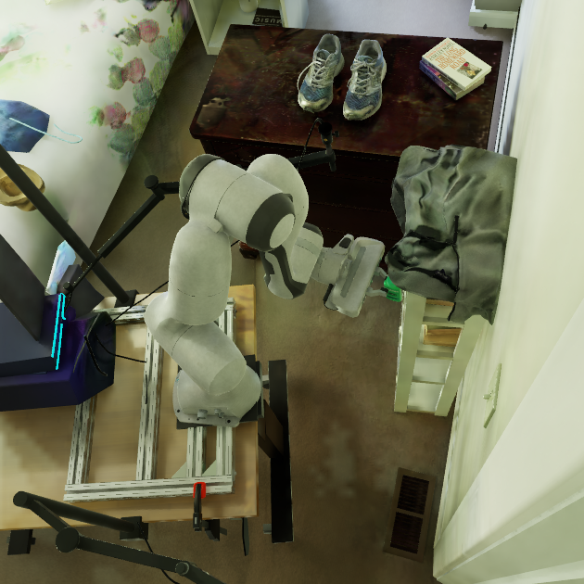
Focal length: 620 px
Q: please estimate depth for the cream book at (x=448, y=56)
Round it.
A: 1.9 m
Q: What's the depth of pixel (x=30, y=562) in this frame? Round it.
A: 2.2 m
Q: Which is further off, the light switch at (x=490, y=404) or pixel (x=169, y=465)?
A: pixel (x=169, y=465)
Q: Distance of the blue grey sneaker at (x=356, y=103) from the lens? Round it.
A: 1.8 m
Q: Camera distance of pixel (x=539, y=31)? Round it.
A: 1.5 m
